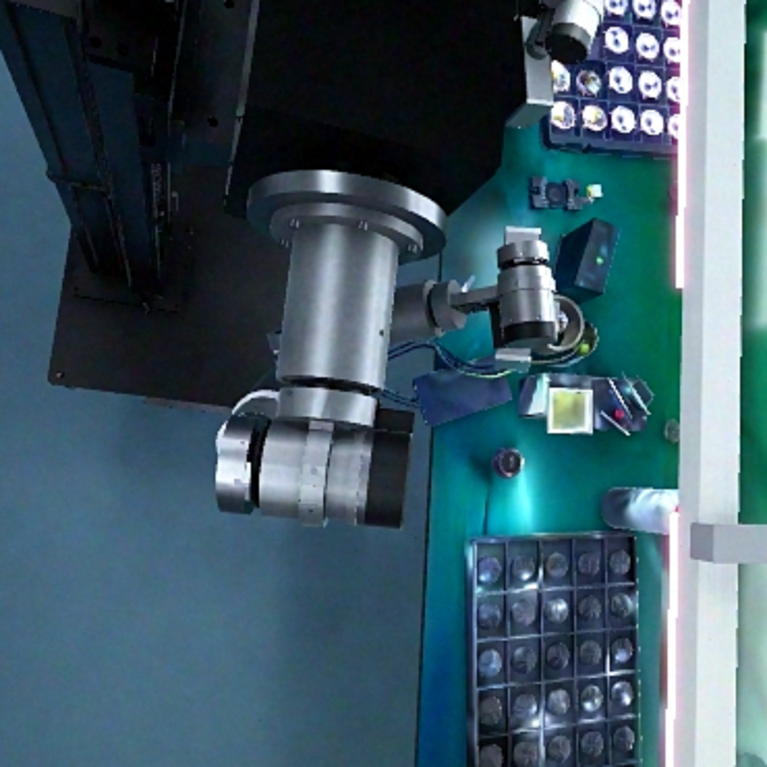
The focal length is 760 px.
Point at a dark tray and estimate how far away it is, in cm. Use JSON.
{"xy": [641, 146], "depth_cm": 130.5}
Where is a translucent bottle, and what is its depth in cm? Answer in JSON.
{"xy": [639, 502], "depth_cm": 114.7}
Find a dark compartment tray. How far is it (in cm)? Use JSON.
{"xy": [544, 751], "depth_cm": 116.6}
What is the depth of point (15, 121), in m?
1.68
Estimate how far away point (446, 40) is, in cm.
54.2
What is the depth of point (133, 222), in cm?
98.7
